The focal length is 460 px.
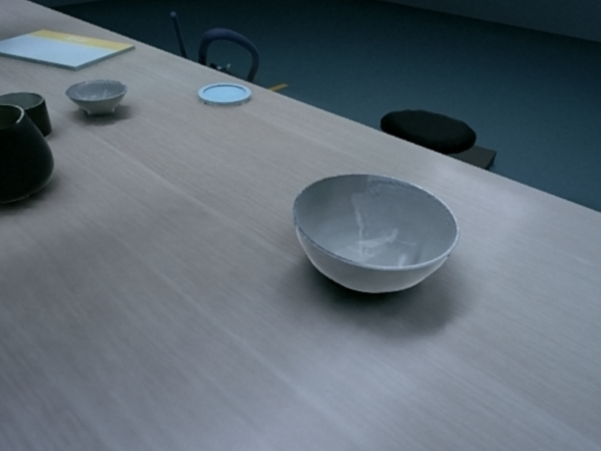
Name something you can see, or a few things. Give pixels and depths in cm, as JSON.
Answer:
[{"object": "white bowl", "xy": [354, 251], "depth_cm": 38.8}, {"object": "light blue round disc", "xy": [230, 90], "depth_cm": 68.5}, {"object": "dark arched tube", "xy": [204, 53], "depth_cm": 232.2}, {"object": "small grey bowl", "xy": [99, 90], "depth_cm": 62.2}]

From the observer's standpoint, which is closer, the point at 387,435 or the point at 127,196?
the point at 387,435

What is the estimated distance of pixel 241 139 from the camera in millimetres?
564

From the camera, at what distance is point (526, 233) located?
1.410 feet

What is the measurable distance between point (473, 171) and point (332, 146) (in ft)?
0.542

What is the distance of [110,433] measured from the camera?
0.261 metres

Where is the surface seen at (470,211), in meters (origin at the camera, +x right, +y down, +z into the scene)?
(0.168, -0.014, 0.455)

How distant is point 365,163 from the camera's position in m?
0.526

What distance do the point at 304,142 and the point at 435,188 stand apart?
6.63 inches

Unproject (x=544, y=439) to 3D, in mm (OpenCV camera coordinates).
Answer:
(141, 123, 267)

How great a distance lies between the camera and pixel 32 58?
75.3 centimetres

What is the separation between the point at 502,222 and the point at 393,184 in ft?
0.408

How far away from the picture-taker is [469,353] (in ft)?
1.034

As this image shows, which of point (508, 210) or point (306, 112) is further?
point (306, 112)

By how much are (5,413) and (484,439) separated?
0.276m

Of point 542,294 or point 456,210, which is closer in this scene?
point 542,294

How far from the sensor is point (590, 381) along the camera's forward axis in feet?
0.987

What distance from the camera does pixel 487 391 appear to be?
292mm
